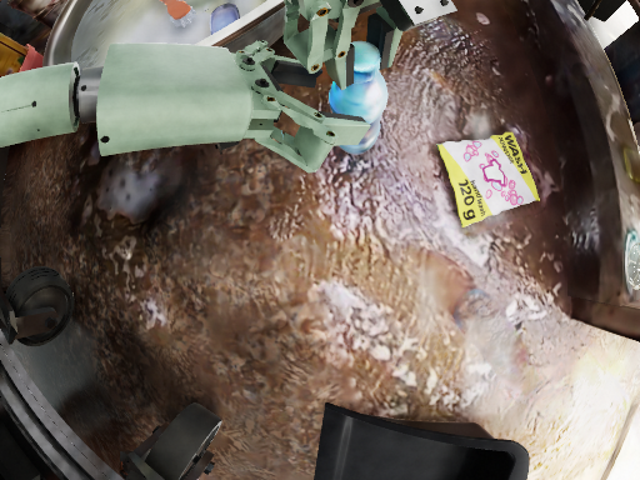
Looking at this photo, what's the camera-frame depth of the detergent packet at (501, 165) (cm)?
roughly 31.6 centimeters
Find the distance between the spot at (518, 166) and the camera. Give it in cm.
roughly 31.5 centimeters
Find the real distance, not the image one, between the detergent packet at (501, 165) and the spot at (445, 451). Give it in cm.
roughly 42.1 centimeters
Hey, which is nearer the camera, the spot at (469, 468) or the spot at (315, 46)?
the spot at (315, 46)
